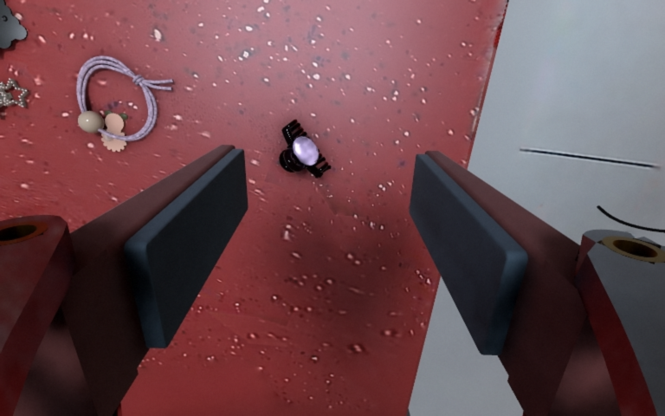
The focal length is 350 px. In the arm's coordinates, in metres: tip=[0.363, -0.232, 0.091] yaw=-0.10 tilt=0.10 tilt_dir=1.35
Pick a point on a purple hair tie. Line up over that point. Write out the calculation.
Purple hair tie: pixel (111, 137)
Going straight down, the gripper lands at: (328, 137)
Offset right in the image ≈ -0.147 m
Offset up in the image ≈ -0.003 m
Image right, in the arm's axes = (cos(yaw), sin(yaw)) = (cos(-0.10), sin(-0.10)) = (0.995, -0.100)
Image up, in the arm's axes = (-sin(yaw), cos(yaw)) = (0.100, 0.995)
Move = offset right × image right + offset up × image up = -0.147 × (0.995, -0.100) + (-0.003) × (0.100, 0.995) = (-0.147, 0.012) m
New position = tip + move = (0.363, -0.232) + (-0.147, 0.012) = (0.216, -0.220) m
Distance to move = √((-0.147)² + 0.012²) = 0.147 m
Lined up before the move (within 0.02 m)? 0.147 ≥ 0.02, so no
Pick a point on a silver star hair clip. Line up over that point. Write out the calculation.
Silver star hair clip: pixel (7, 102)
Going straight down, the gripper lands at: (328, 137)
Offset right in the image ≈ -0.215 m
Offset up in the image ≈ 0.018 m
Image right, in the arm's axes = (cos(yaw), sin(yaw)) = (cos(-0.10), sin(-0.10)) = (0.995, -0.100)
Image up, in the arm's axes = (-sin(yaw), cos(yaw)) = (0.100, 0.995)
Move = offset right × image right + offset up × image up = -0.215 × (0.995, -0.100) + 0.018 × (0.100, 0.995) = (-0.212, 0.039) m
New position = tip + move = (0.363, -0.232) + (-0.212, 0.039) = (0.151, -0.193) m
Distance to move = √((-0.212)² + 0.039²) = 0.216 m
Lined up before the move (within 0.02 m)? 0.216 ≥ 0.02, so no
